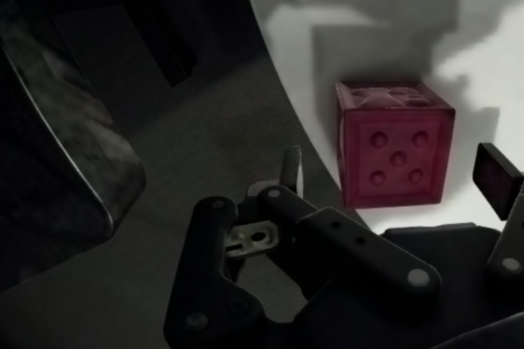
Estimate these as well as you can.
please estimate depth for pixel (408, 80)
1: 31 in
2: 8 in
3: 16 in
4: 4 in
2: 8 in
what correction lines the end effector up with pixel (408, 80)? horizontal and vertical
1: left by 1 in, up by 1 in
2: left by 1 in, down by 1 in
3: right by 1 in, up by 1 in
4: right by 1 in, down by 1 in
3: right by 1 in, up by 1 in
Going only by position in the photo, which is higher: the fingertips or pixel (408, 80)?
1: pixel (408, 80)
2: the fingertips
1: pixel (408, 80)
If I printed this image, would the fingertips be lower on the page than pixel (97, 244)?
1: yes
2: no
2: no
